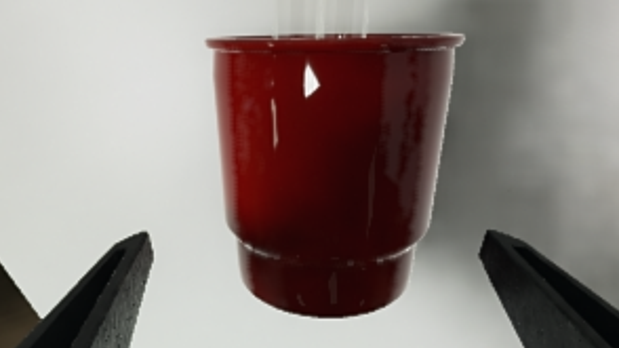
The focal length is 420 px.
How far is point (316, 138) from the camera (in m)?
0.113
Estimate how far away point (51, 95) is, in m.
0.188
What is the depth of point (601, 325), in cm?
9.0
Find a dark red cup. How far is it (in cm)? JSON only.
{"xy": [331, 211], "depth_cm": 12.2}
